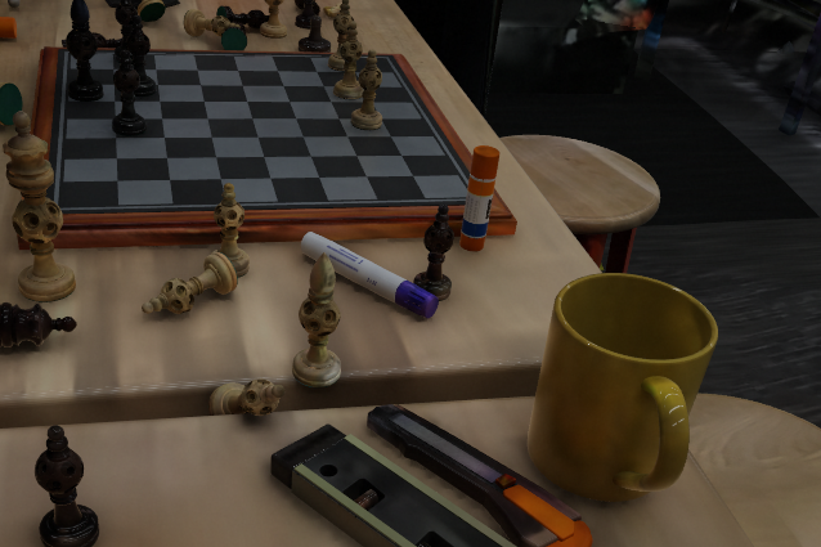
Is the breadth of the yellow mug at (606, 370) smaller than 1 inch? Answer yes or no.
no

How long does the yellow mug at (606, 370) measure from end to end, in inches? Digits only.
5.0

